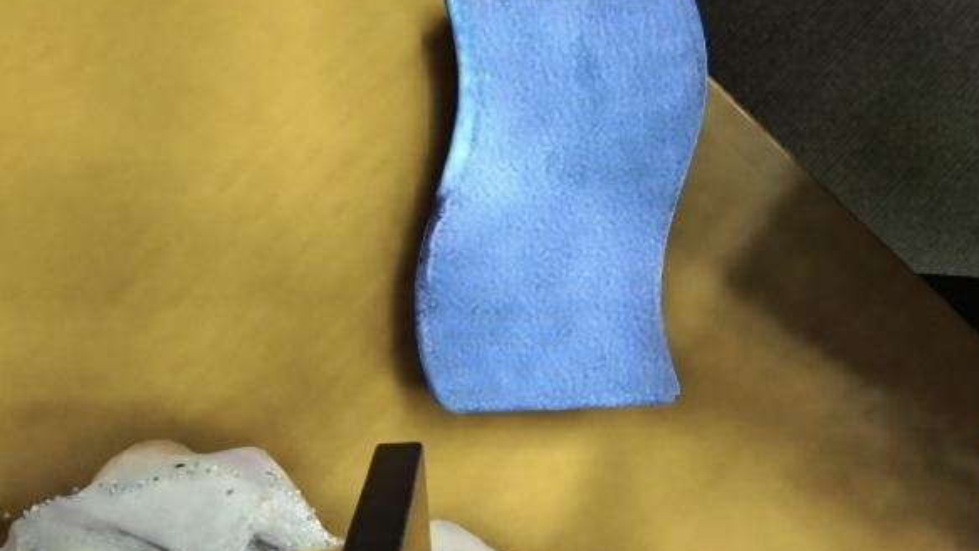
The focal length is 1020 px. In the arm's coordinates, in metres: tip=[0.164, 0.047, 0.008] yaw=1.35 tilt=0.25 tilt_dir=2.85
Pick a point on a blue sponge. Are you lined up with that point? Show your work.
Blue sponge: pixel (536, 126)
Where the gripper would land: (634, 385)
Offset right in the picture ≈ -0.023 m
Offset up in the picture ≈ 0.065 m
Picture right, in the arm's axes = (cos(yaw), sin(yaw)) = (cos(1.35), sin(1.35)) = (0.219, 0.976)
Picture up, in the arm's axes = (-sin(yaw), cos(yaw)) = (-0.976, 0.219)
Move = offset right · picture right + offset up · picture up = -0.023 · (0.219, 0.976) + 0.065 · (-0.976, 0.219) = (-0.068, -0.008) m
Goal = tip + move = (0.164, 0.047) + (-0.068, -0.008) = (0.096, 0.039) m
Length of the move = √((-0.068)² + (-0.008)²) = 0.068 m
Lined up (within 0.02 m)? 0.068 ≥ 0.02, so no
